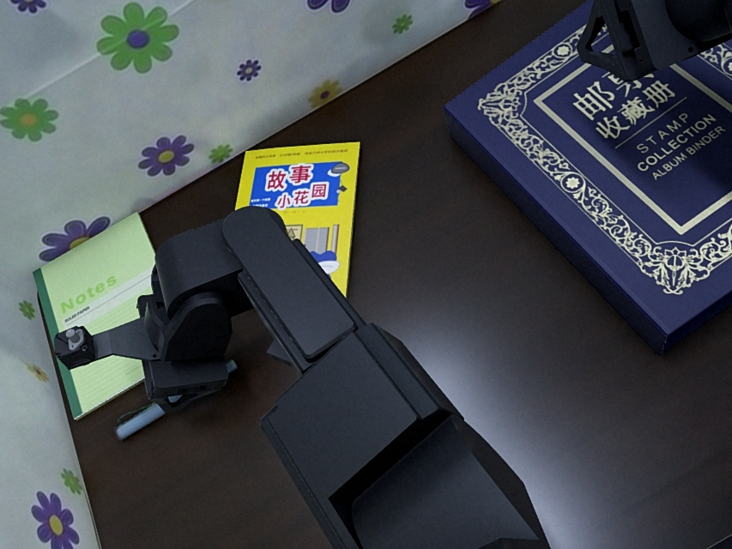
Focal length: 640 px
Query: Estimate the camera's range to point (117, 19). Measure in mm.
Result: 568 millimeters
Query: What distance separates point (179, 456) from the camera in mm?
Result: 641 millimeters
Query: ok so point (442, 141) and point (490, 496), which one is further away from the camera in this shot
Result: point (442, 141)
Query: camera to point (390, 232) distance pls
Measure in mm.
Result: 694 millimeters
